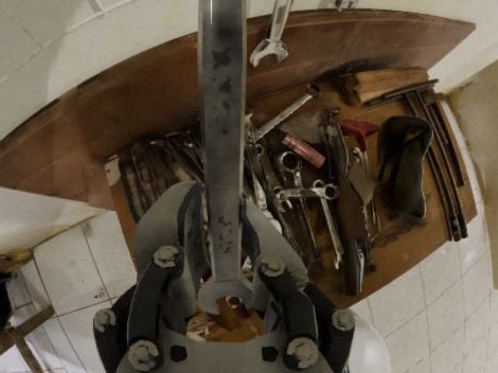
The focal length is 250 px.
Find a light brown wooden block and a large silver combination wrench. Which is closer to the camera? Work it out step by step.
Light brown wooden block: pixel (383, 82), depth: about 31.3 cm
Large silver combination wrench: pixel (220, 40), depth: about 7.2 cm
Depths: 7.2 < 31.3
Answer: large silver combination wrench
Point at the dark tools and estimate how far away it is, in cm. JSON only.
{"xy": [127, 165], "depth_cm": 31.8}
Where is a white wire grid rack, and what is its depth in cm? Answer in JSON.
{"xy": [42, 46], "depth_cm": 12.3}
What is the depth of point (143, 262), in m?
0.09
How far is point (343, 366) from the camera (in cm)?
6.4
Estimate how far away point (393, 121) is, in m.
0.33
